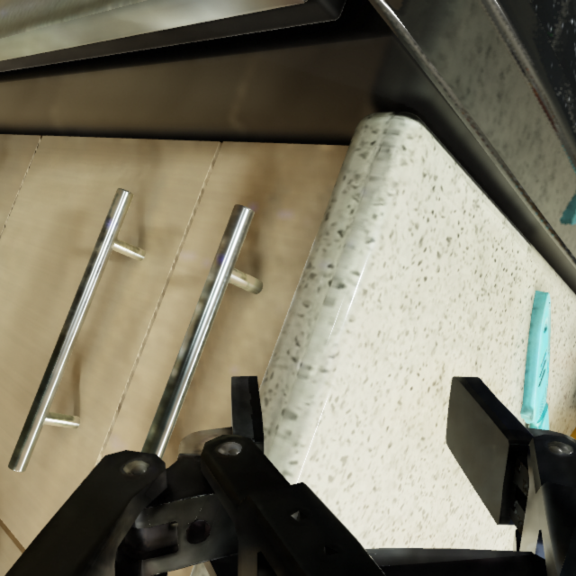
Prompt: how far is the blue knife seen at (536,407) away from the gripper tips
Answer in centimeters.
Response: 32.3

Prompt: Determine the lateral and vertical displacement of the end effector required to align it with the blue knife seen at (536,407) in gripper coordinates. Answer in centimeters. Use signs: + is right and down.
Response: 18.6, 12.0

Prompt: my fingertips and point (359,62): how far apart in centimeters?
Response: 15.7

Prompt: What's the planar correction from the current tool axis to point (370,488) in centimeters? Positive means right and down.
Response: 3.5, 10.4

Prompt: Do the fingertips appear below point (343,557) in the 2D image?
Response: no

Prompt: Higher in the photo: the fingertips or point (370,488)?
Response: the fingertips

